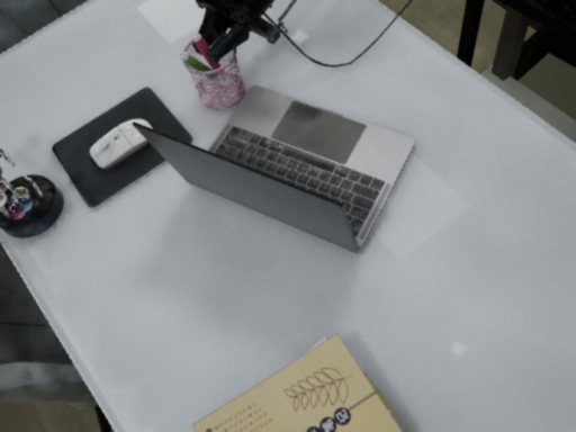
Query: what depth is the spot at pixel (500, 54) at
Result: 1.410 m
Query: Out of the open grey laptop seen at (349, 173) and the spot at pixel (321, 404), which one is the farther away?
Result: the open grey laptop seen at (349, 173)
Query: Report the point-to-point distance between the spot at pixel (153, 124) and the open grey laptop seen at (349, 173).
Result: 0.347 m
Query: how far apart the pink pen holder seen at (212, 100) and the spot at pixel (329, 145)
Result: 0.226 m
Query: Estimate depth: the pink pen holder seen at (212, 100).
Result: 1.011 m
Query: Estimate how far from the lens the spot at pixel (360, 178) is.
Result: 0.894 m
